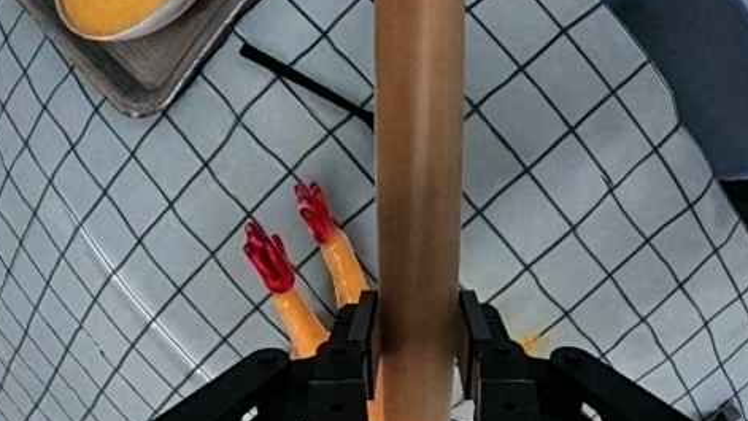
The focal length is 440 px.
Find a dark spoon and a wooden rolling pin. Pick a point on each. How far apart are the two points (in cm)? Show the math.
Dark spoon: at (248, 51), depth ≈ 23.3 cm
Wooden rolling pin: at (424, 124), depth ≈ 11.6 cm
Difference across the image ≈ 12.9 cm
Depth difference = 23.3 - 11.6 = 11.7 cm
Straight-line distance = √(difference across the image² + depth difference²) = √(12.9² + 11.7²) = 17.4 cm
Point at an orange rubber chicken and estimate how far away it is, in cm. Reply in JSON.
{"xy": [275, 259], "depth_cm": 18.6}
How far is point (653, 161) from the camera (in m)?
0.242
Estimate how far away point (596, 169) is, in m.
0.249
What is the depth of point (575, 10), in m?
0.226
